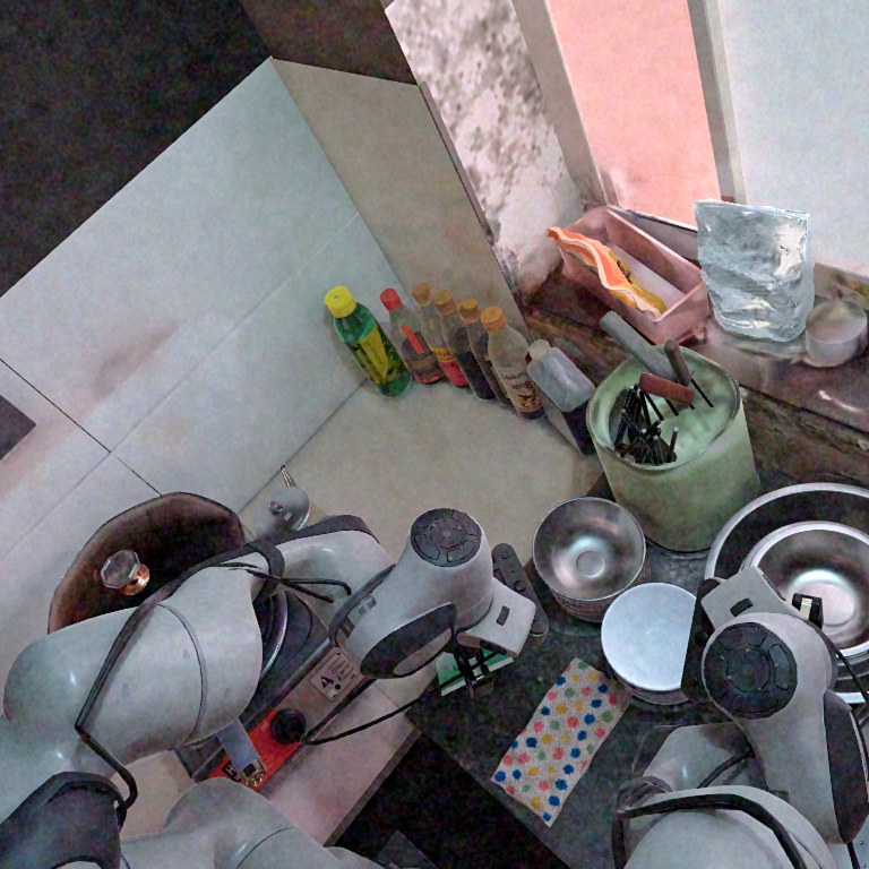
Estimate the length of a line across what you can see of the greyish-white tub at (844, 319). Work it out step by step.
Physical span: about 8.4 cm
Endpoints: (835, 300), (835, 364)
Apparent span = 364 - 300 = 64 px
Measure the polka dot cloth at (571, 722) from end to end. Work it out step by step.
Physical span: about 20.1 cm
Endpoints: (520, 802), (603, 673)
Apparent span = sqrt((603 - 520)^2 + (802 - 673)^2) = 153 px
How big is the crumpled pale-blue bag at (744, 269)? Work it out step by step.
Physical span: about 13.9 cm
Endpoints: (701, 274), (814, 263)
Apparent span = sqrt((814 - 701)^2 + (274 - 263)^2) = 114 px
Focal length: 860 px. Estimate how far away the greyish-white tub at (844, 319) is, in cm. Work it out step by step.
Depth = focal length * physical span / apparent span = 860 * 8.4 / 64 = 112.9 cm
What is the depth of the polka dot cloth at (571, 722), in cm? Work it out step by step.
Depth = focal length * physical span / apparent span = 860 * 20.1 / 153 = 113.0 cm
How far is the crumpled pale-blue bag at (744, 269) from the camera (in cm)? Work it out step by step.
Depth = focal length * physical span / apparent span = 860 * 13.9 / 114 = 104.9 cm
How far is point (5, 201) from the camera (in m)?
1.147
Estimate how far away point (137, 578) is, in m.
1.234
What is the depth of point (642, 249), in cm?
131.6
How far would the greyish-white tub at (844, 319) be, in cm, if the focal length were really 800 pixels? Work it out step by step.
Depth = focal length * physical span / apparent span = 800 * 8.4 / 64 = 105.0 cm
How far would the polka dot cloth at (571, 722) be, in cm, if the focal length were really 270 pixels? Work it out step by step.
Depth = focal length * physical span / apparent span = 270 * 20.1 / 153 = 35.5 cm
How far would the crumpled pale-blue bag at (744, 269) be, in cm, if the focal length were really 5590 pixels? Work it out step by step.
Depth = focal length * physical span / apparent span = 5590 * 13.9 / 114 = 681.6 cm
